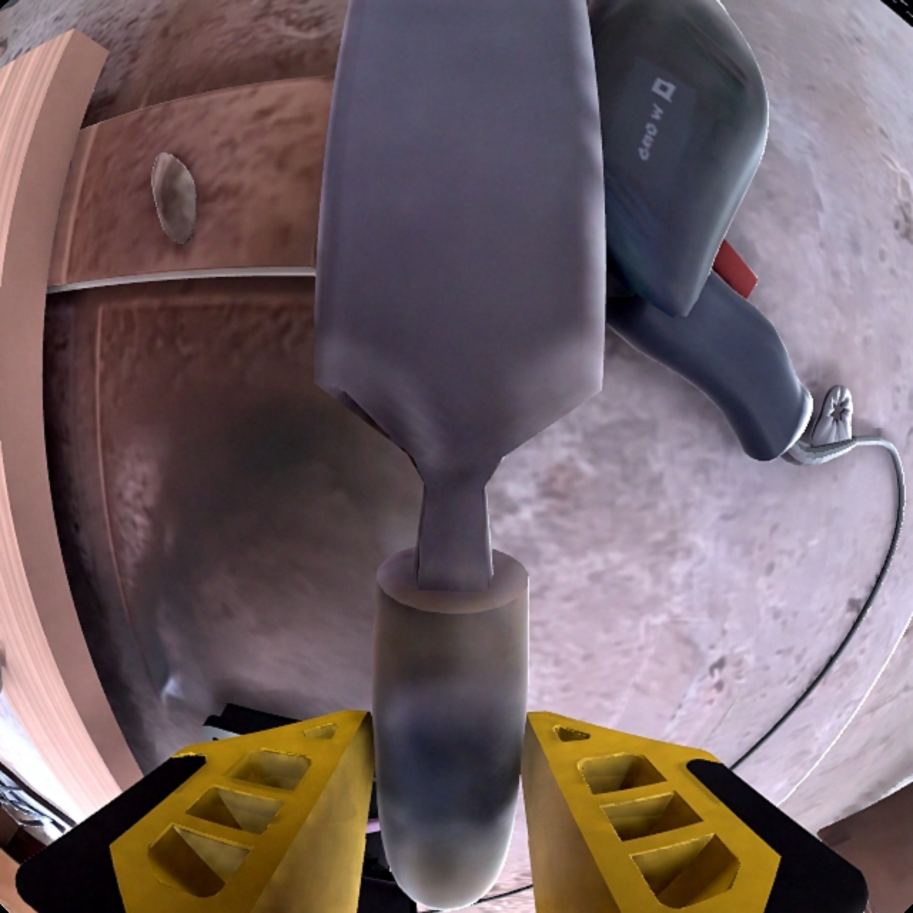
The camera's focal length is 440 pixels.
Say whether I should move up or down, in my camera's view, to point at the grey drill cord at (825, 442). Up
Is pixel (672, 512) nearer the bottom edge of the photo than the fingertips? No
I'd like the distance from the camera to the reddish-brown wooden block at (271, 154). Approx. 0.129m
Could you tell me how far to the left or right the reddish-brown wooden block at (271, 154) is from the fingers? 0.068m to the left
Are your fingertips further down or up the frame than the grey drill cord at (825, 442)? Down
